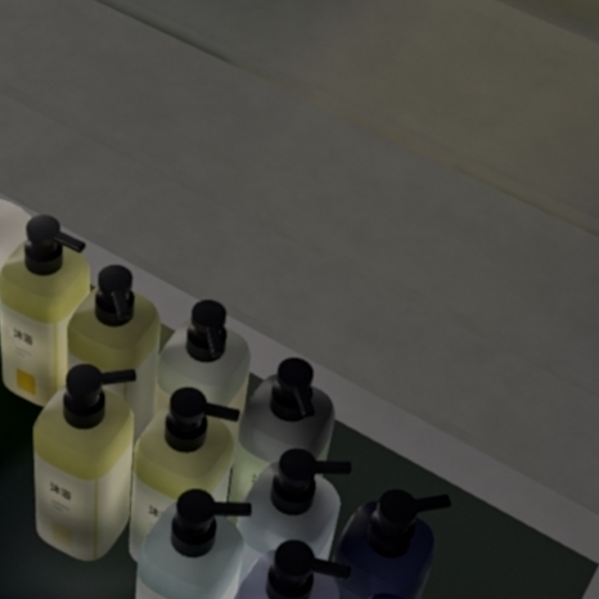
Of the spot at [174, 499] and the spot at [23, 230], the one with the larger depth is the spot at [23, 230].
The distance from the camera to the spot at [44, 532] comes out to 1110 mm.
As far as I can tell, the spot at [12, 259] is 1117 mm from the camera.
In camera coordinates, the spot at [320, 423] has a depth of 1050 mm.
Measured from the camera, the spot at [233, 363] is 1076 mm away.
